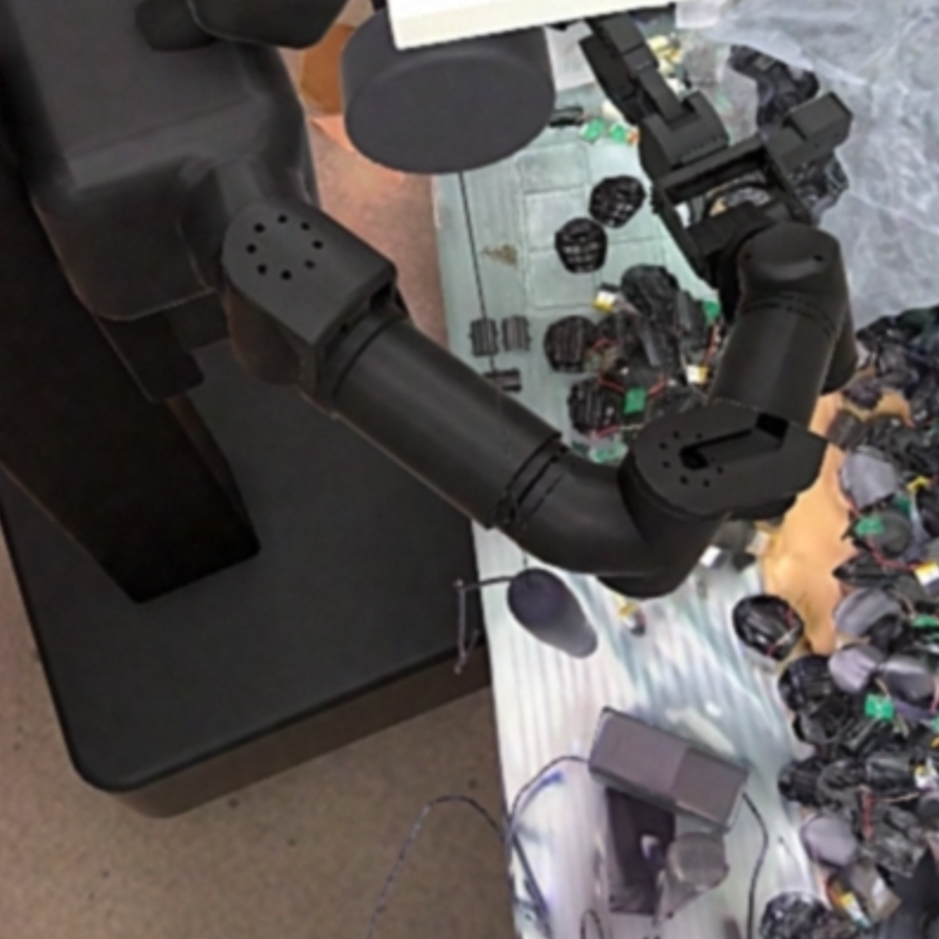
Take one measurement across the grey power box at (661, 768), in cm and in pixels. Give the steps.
Real size ≈ 13.1 cm
Endpoints: (593, 740), (741, 802)
Apparent size = sqrt((741 - 593)^2 + (802 - 740)^2) = 160 px
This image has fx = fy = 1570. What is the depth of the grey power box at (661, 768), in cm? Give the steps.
Depth = focal length * real size / apparent size = 1570 * 13.1 / 160 = 128.5 cm
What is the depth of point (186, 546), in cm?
189.7
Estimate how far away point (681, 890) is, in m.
1.284
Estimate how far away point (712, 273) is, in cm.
126.8
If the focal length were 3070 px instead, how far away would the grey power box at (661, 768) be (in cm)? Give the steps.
Depth = focal length * real size / apparent size = 3070 * 13.1 / 160 = 251.4 cm
